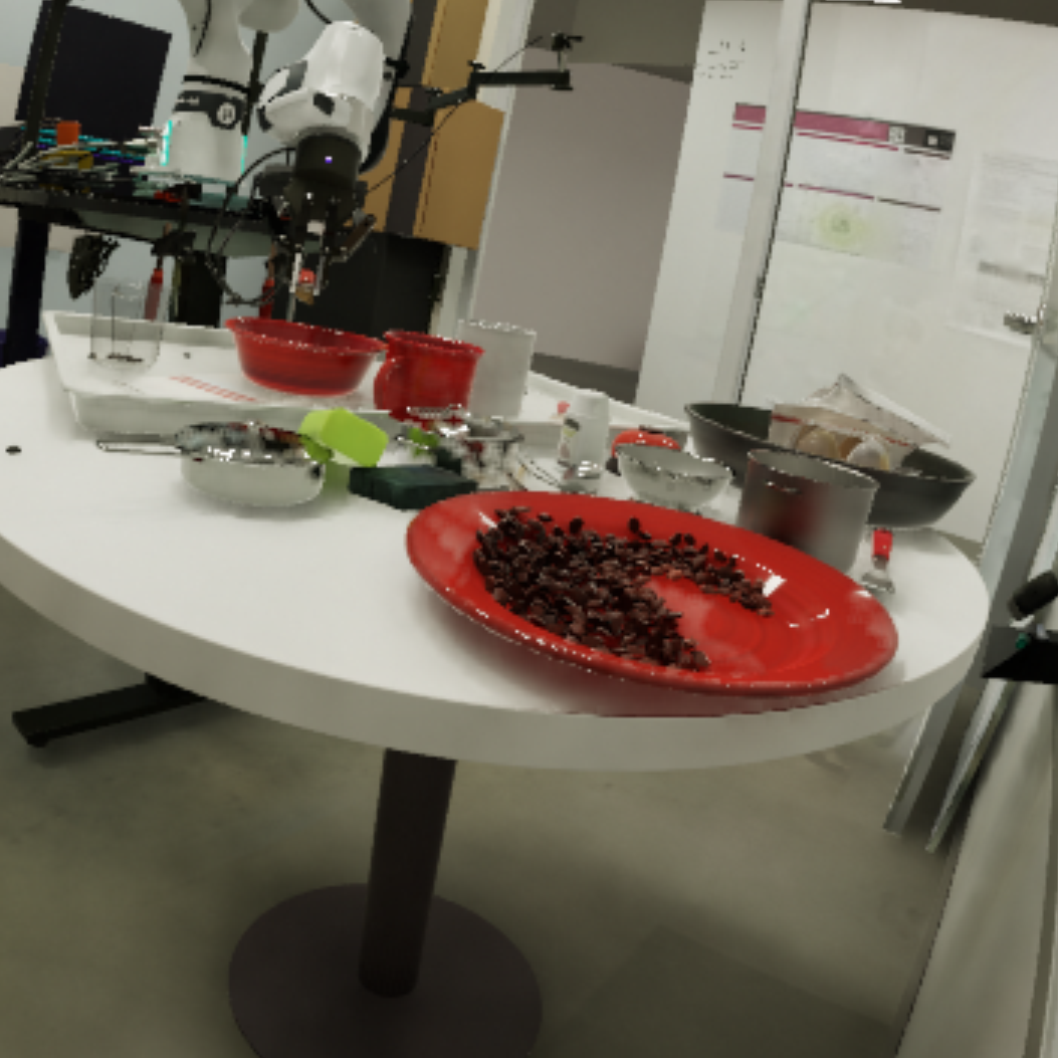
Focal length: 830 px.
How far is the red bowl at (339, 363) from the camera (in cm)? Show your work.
Real span ≈ 12.7 cm
Opposite edges: (235, 348), (367, 370)
Apparent span = √((367 − 235)² + (370 − 348)²) = 134 px
Distance from the camera = focal length × real span / apparent span = 830 × 12.7 / 134 = 78.7 cm
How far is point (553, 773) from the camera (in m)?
1.45
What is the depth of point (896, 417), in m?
0.72
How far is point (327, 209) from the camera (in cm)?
84.7
